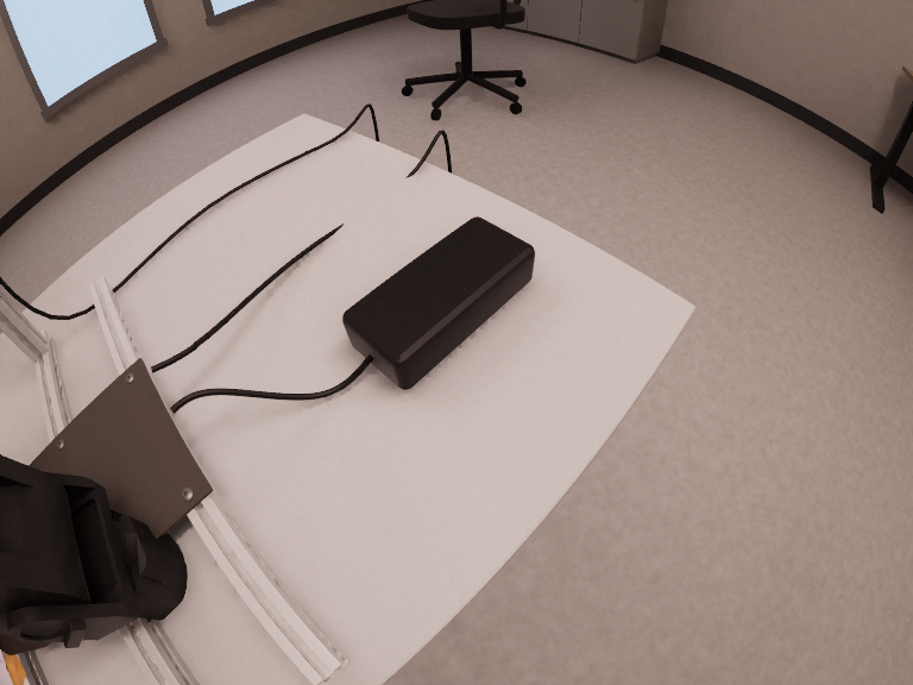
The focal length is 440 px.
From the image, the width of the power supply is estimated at 6.2 cm.
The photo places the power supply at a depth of 27.8 cm.
